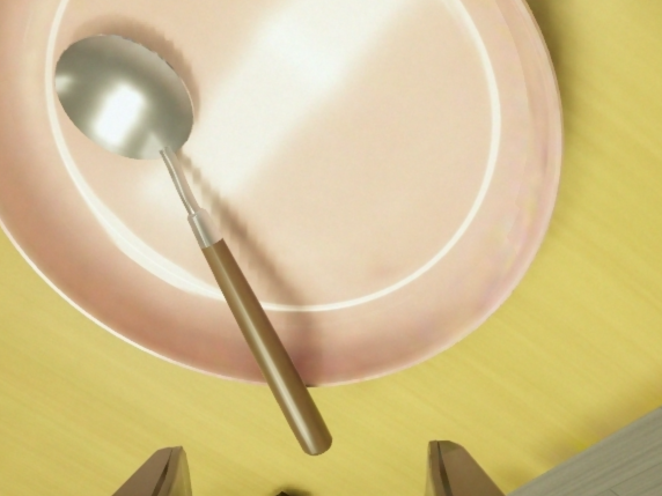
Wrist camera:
Which of point (181, 422) and the spoon at (112, 71) is the camera farther from?
Answer:
point (181, 422)
I want to know how far point (192, 290) is from the camera. (in centimeters)
Answer:
~34.9 cm
Looking at this photo, what's the depth of point (198, 43)? (in centimeters)
Answer:
~28.3 cm
Which is nearer to the camera, would you say: point (115, 16) or point (333, 356)?
Answer:
point (115, 16)
